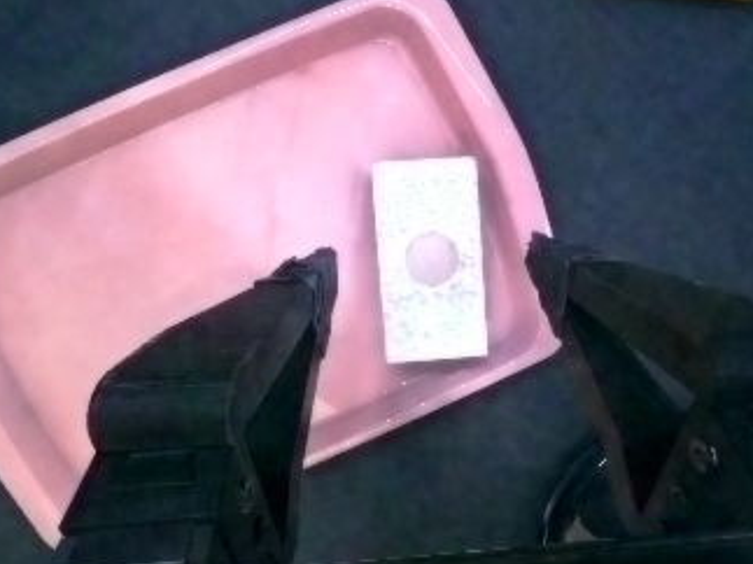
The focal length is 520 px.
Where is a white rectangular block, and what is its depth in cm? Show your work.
Location: (420, 222)
Opposite edges: (423, 158), (436, 358)
Apparent span = sqrt((436 - 423)^2 + (358 - 158)^2) = 200 px
Actual span ≈ 7.0 cm
Distance = focal length * actual span / apparent span = 520 * 7.0 / 200 = 18.2 cm
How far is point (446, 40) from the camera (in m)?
0.19
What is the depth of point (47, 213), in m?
0.19
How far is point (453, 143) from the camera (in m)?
0.20
